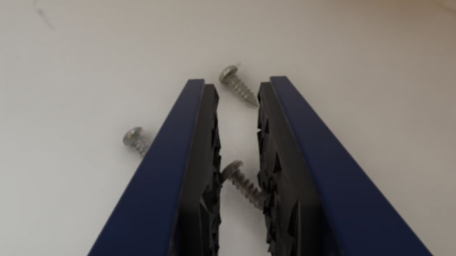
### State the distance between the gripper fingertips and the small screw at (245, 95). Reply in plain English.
The small screw at (245, 95) is located 3.1 cm from the end effector's fingertips.

